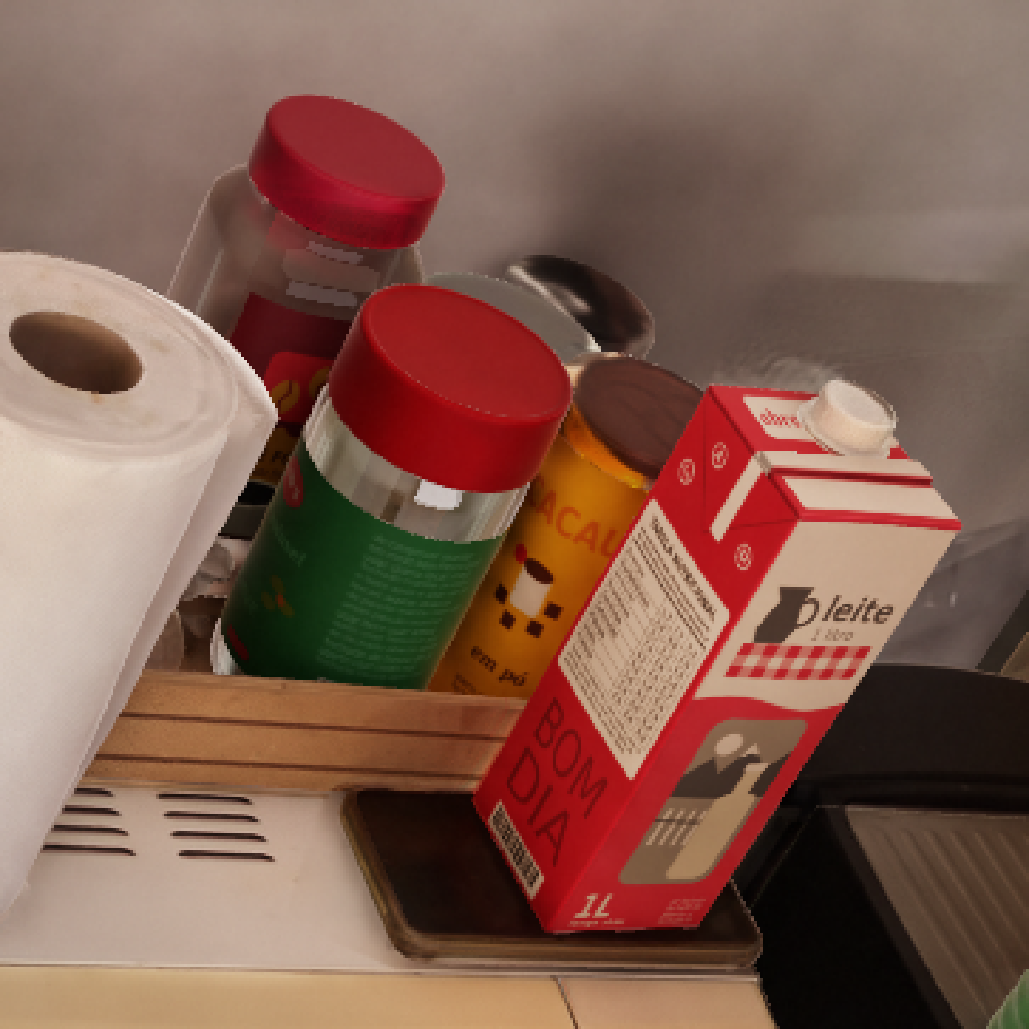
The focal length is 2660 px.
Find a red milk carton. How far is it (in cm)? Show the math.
Location: (630, 786)
Edge pixels: (584, 606), (819, 741)
Size in pixels = √((819 − 584)² + (741 − 606)²) = 271 px
Actual size ≈ 9.5 cm
Depth = focal length × actual size / size in pixels = 2660 × 9.5 / 271 = 93.2 cm
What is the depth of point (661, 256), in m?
1.223
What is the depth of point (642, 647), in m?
0.920
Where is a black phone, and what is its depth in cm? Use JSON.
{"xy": [471, 897], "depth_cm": 95.9}
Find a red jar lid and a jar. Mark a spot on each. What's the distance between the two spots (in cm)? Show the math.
Red jar lid: pixel (466, 386), depth ≈ 92.0 cm
Jar: pixel (350, 559), depth ≈ 94.6 cm
Offset in the image plane ≈ 7.2 cm
Depth offset = 94.6 − 92.0 = 2.6 cm
Total distance = √(offset in the image plane² + depth offset²) = √(7.2² + 2.6²) = 7.7 cm
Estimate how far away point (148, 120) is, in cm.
109.1
